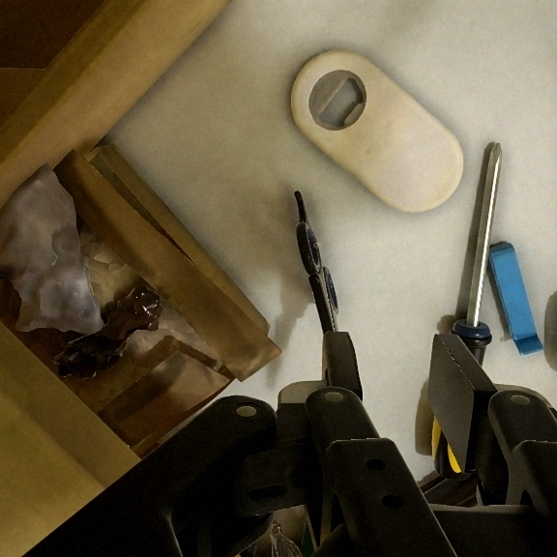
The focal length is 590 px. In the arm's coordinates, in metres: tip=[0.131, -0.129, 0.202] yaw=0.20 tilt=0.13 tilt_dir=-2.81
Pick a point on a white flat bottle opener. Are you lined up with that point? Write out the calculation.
White flat bottle opener: pixel (412, 170)
Where the gripper would land: (373, 226)
Offset right in the picture ≈ 0.018 m
Offset up in the picture ≈ 0.034 m
Picture right, in the arm's axes = (cos(yaw), sin(yaw)) = (cos(0.20), sin(0.20)) = (0.980, 0.199)
Picture up, in the arm's axes = (-sin(yaw), cos(yaw)) = (-0.199, 0.980)
Move = offset right · picture right + offset up · picture up = 0.018 · (0.980, 0.199) + 0.034 · (-0.199, 0.980) = (0.011, 0.037) m
New position = tip + move = (0.131, -0.129) + (0.011, 0.037) = (0.142, -0.092) m
Length of the move = √(0.011² + 0.037²) = 0.039 m
Lined up (within 0.02 m)? 0.039 ≥ 0.02, so no
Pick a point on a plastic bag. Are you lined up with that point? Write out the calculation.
Plastic bag: pixel (3, 250)
Where the gripper would land: (373, 226)
Offset right in the picture ≈ -0.194 m
Offset up in the picture ≈ -0.013 m
Picture right, in the arm's axes = (cos(yaw), sin(yaw)) = (cos(0.20), sin(0.20)) = (0.980, 0.199)
Picture up, in the arm's axes = (-sin(yaw), cos(yaw)) = (-0.199, 0.980)
Move = offset right · picture right + offset up · picture up = -0.194 · (0.980, 0.199) + (-0.013) · (-0.199, 0.980) = (-0.188, -0.051) m
New position = tip + move = (0.131, -0.129) + (-0.188, -0.051) = (-0.057, -0.180) m
Length of the move = √((-0.188)² + (-0.051)²) = 0.195 m
Lined up (within 0.02 m)? 0.195 ≥ 0.02, so no
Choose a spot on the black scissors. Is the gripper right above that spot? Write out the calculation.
Black scissors: pixel (316, 275)
Where the gripper would land: (373, 226)
Offset right in the picture ≈ -0.029 m
Offset up in the picture ≈ -0.019 m
Picture right, in the arm's axes = (cos(yaw), sin(yaw)) = (cos(0.20), sin(0.20)) = (0.980, 0.199)
Picture up, in the arm's axes = (-sin(yaw), cos(yaw)) = (-0.199, 0.980)
Move = offset right · picture right + offset up · picture up = -0.029 · (0.980, 0.199) + (-0.019) · (-0.199, 0.980) = (-0.025, -0.024) m
New position = tip + move = (0.131, -0.129) + (-0.025, -0.024) = (0.106, -0.153) m
Length of the move = √((-0.025)² + (-0.024)²) = 0.035 m
Lined up (within 0.02 m)? 0.035 ≥ 0.02, so no
